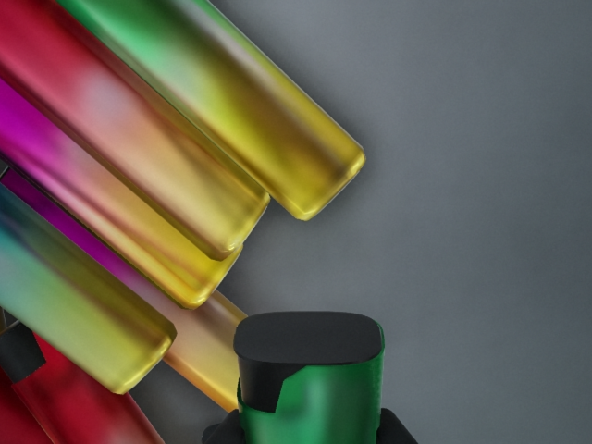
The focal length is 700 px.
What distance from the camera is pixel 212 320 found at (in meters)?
0.157

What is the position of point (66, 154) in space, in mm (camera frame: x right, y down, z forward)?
(-46, -14, 139)

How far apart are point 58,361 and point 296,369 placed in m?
0.083

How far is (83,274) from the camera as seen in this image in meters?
0.144

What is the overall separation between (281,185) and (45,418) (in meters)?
0.073

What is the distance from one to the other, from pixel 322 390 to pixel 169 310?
0.229 feet

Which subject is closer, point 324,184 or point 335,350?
point 335,350

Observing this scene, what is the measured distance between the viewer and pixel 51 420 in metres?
0.151

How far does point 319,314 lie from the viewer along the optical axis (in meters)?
0.098

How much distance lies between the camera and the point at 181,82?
5.51 inches

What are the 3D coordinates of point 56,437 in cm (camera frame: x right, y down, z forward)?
(-5.3, 4.7, 15.2)

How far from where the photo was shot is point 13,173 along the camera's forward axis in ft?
0.482

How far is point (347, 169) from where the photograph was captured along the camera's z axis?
145mm

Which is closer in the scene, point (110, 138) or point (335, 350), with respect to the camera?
point (335, 350)

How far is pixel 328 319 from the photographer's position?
0.097 meters
